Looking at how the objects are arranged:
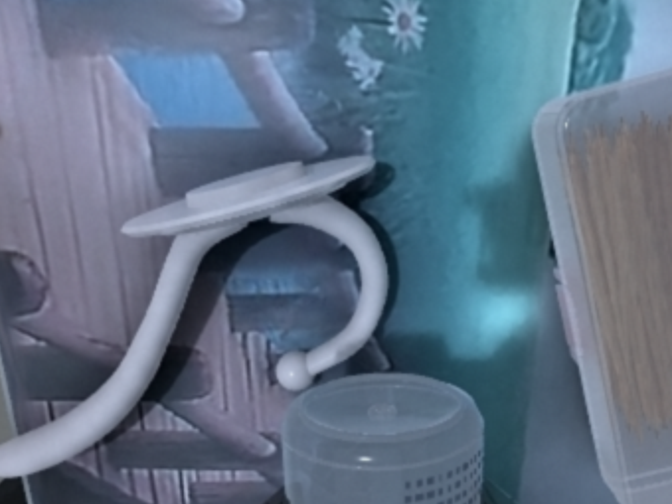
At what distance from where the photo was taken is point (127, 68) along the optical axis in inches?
5.51

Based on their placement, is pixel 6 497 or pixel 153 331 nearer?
pixel 153 331

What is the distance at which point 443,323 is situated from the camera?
0.143 metres

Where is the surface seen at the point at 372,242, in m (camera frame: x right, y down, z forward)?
(0.008, -0.002, 0.129)

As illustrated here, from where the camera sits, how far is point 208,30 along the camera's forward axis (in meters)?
0.137

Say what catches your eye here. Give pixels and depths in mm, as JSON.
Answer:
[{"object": "white hook", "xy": [46, 445], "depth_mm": 144}]

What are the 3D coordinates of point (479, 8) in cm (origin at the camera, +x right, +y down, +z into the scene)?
(3.0, -5.0, 13.0)

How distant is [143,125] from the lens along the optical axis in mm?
142

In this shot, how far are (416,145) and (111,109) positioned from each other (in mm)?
65

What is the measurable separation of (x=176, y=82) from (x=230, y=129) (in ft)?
0.047

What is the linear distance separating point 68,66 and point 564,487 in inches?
5.87

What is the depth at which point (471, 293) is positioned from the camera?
141mm

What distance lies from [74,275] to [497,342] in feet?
0.323

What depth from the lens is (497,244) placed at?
0.453ft

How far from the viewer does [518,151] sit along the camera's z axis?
0.134m

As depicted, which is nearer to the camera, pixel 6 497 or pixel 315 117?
pixel 315 117

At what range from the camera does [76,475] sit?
159 mm
